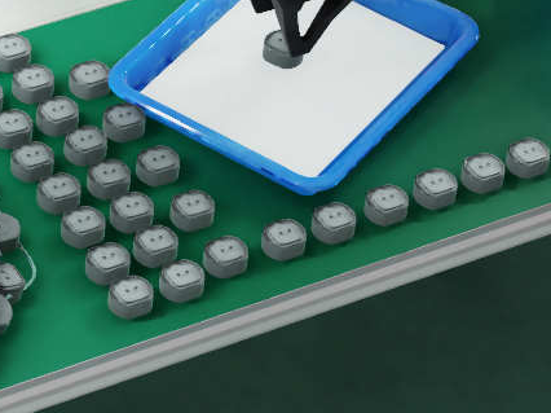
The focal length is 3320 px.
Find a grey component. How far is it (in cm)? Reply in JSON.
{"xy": [185, 288], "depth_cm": 207.5}
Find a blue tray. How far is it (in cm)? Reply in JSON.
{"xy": [176, 29], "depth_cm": 224.8}
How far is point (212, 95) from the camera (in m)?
2.227
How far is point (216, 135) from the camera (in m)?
2.166
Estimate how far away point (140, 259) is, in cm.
210.3
